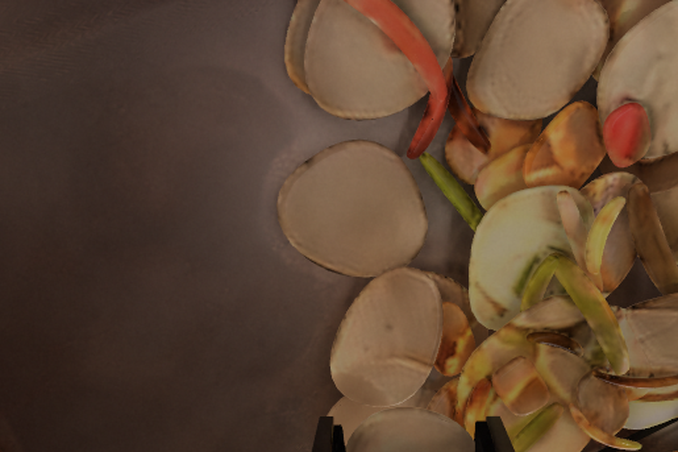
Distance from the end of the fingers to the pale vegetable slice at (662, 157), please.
approximately 5.1 inches
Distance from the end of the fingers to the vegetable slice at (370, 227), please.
approximately 2.8 inches
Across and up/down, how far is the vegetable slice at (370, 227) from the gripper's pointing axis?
left 0.4 inches, up 1.9 inches
